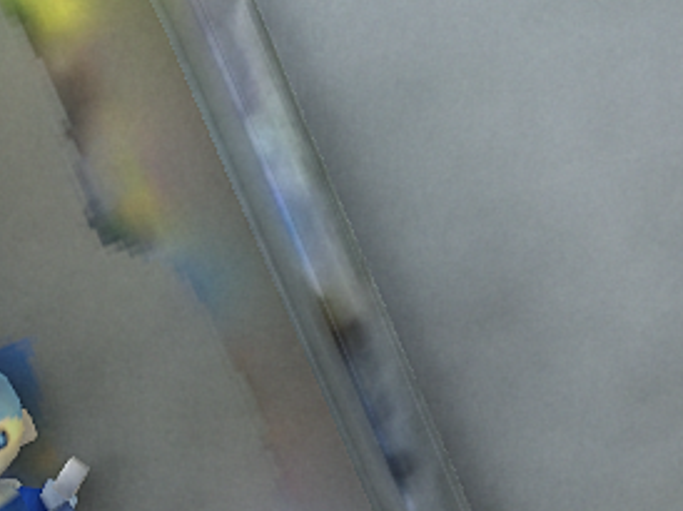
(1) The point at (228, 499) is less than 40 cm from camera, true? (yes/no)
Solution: Yes.
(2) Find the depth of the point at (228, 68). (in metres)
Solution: 0.20 m.
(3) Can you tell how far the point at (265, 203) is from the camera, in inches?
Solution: 8 in.
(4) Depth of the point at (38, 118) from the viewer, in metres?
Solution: 0.22 m.
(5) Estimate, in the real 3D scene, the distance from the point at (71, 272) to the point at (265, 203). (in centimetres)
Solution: 4 cm.
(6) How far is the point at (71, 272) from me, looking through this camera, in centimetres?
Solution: 23 cm.
